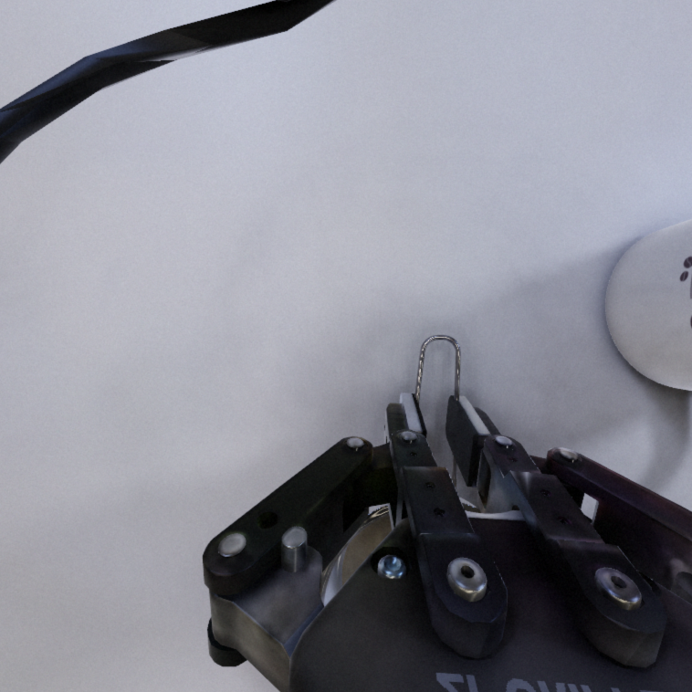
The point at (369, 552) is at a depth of 18.0cm.
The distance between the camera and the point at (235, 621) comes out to 7.4cm.
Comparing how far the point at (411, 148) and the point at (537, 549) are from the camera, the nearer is the point at (537, 549).
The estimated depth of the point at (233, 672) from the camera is 18.6cm.
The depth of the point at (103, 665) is 18.7cm.
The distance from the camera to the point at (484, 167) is 17.2cm.
